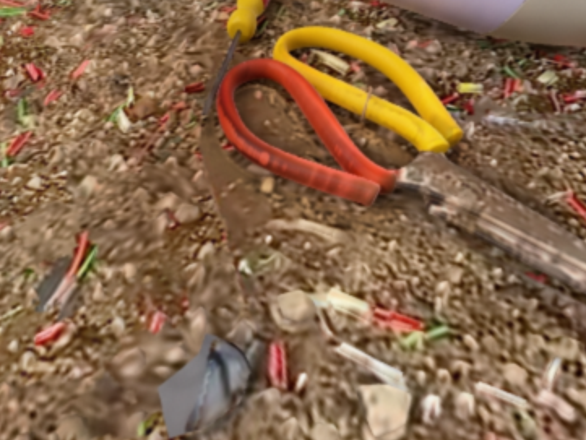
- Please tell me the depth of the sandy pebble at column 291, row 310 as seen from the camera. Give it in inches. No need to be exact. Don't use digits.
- Six inches
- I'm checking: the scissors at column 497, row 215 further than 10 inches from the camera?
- Nope
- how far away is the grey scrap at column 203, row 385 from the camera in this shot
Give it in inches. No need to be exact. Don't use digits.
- Five inches
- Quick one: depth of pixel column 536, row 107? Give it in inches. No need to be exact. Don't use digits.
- Nine inches
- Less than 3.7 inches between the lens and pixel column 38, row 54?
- Nope
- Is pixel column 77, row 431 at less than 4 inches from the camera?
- Nope
